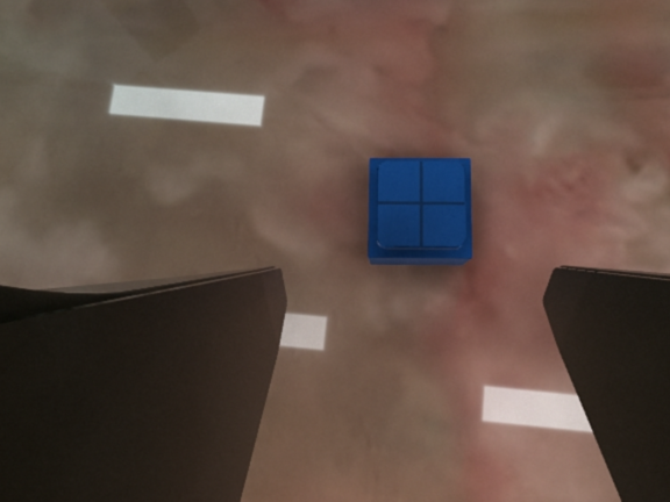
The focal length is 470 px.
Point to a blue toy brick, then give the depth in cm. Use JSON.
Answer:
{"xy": [404, 194], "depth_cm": 14.0}

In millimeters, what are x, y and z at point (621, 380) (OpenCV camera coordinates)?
(47, 21, 74)

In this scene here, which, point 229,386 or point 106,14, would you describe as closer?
point 229,386

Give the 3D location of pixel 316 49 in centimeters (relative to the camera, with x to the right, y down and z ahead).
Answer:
(-0.6, -7.5, 17.6)

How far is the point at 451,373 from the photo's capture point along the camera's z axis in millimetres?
154

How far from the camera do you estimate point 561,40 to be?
16.6 cm

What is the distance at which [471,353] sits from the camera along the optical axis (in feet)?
0.505

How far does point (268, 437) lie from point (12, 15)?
0.185 meters

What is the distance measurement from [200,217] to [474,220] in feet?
0.315

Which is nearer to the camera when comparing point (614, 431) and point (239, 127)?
point (614, 431)

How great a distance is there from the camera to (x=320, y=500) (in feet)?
0.502

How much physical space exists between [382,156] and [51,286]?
124mm

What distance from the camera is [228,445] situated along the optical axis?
0.074m

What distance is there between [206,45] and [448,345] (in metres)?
0.140

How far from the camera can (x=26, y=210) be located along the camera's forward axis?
179 millimetres

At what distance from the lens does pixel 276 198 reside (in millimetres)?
169

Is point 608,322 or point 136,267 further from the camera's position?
point 136,267

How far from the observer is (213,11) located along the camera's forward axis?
18.3cm
